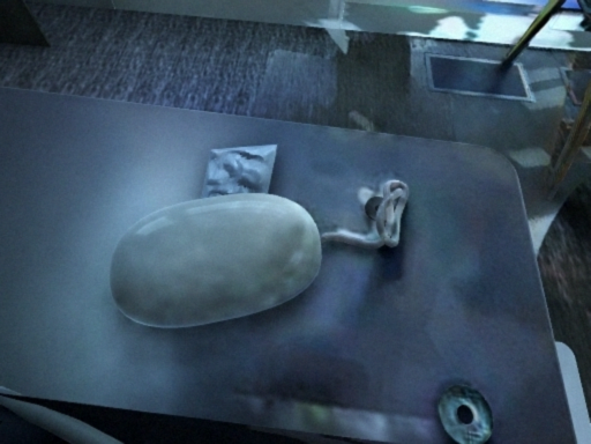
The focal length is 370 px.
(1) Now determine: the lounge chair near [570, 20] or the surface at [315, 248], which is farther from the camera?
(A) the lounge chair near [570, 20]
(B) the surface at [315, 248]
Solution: (A) the lounge chair near [570, 20]
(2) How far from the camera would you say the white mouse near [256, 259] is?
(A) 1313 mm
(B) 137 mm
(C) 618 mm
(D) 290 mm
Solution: (B) 137 mm
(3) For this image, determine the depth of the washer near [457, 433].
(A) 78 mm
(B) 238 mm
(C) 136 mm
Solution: (C) 136 mm
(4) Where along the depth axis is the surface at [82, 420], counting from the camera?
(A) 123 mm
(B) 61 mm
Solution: (A) 123 mm
